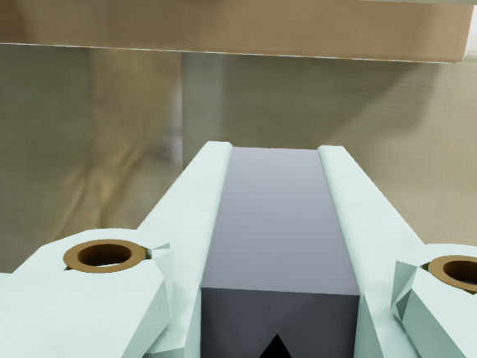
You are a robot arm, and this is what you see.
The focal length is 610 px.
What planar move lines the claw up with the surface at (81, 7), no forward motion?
For a straight-on approach to the surface at (81, 7), shift the end effector 8.8 cm to the left and 2.6 cm up.
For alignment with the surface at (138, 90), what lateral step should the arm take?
The lateral move that lines the hand up with the surface at (138, 90) is 7.9 cm to the left.
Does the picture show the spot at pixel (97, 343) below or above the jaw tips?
The spot at pixel (97, 343) appears below the jaw tips in the picture.
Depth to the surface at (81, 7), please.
The estimated depth of the surface at (81, 7) from the camera is 28.4 cm.
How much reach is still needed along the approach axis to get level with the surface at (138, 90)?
For the fingertips to be even with the surface at (138, 90), the arm must advance 27.3 cm.
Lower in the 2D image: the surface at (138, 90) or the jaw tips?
In the 2D image, the jaw tips appear lower than the surface at (138, 90).
